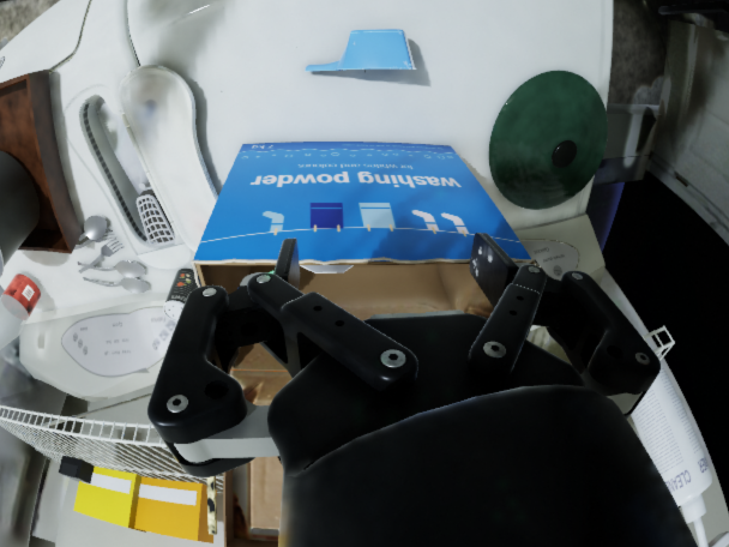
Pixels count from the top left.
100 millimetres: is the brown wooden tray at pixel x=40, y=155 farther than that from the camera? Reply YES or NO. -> YES
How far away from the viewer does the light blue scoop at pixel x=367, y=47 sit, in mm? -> 303 millimetres
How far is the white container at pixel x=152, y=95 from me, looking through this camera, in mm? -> 332 millimetres
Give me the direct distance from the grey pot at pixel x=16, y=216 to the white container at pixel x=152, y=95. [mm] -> 313 millimetres
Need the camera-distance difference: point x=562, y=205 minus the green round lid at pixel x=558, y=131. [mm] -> 127 millimetres
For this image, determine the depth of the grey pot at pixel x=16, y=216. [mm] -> 331 millimetres
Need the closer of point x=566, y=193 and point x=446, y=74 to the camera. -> point x=446, y=74
